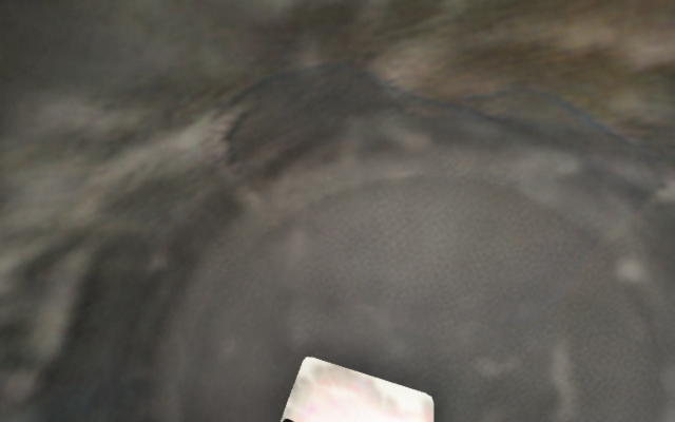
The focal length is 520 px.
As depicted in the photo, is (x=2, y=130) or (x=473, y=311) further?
(x=473, y=311)

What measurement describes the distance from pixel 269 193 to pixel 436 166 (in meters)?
0.037

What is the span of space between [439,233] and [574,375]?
0.157ft

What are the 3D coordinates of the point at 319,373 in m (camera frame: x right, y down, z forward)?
(-0.003, 0.030, 0.094)

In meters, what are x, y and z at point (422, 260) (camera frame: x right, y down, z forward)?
(0.020, 0.011, 0.119)

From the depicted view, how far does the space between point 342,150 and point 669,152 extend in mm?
63

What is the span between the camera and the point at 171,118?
0.267ft

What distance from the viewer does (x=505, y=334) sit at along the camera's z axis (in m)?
0.122

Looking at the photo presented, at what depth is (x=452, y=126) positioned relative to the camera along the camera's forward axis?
4.32 inches

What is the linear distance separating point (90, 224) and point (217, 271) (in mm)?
35

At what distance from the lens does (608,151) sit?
106 mm

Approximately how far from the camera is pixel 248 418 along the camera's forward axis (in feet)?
0.414

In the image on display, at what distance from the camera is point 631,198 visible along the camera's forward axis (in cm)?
11.2

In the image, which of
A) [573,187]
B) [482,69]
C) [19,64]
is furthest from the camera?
[573,187]

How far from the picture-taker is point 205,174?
0.103m

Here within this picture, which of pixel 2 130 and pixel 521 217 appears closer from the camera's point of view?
pixel 2 130

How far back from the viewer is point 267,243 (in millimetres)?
119

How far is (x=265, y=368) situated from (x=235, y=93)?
0.069 metres

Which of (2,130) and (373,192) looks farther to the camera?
(373,192)

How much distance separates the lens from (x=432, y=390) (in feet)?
0.409

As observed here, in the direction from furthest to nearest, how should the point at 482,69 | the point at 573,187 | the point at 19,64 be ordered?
1. the point at 573,187
2. the point at 482,69
3. the point at 19,64

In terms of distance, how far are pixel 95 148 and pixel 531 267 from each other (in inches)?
3.69

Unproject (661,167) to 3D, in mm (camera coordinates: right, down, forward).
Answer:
(64, -9, 102)
